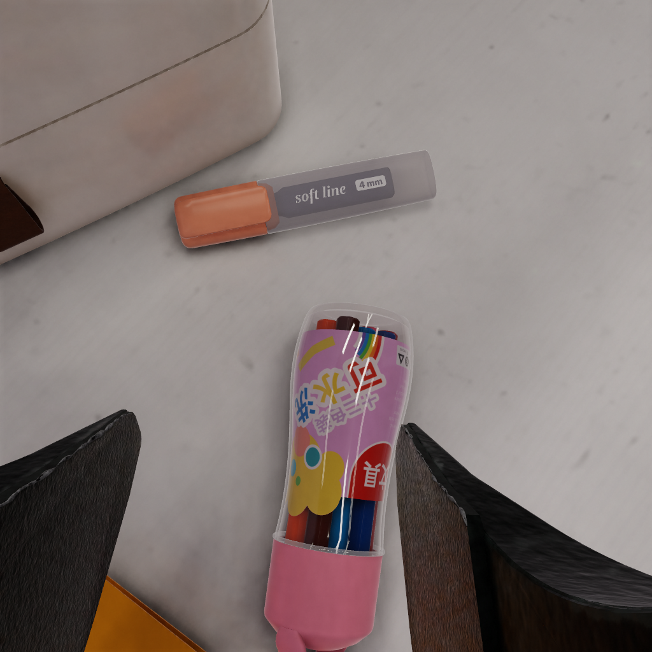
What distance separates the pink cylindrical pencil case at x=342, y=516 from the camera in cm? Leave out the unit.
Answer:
23.2
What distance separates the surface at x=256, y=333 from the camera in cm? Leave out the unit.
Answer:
29.3
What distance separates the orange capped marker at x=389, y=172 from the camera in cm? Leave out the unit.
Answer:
29.4
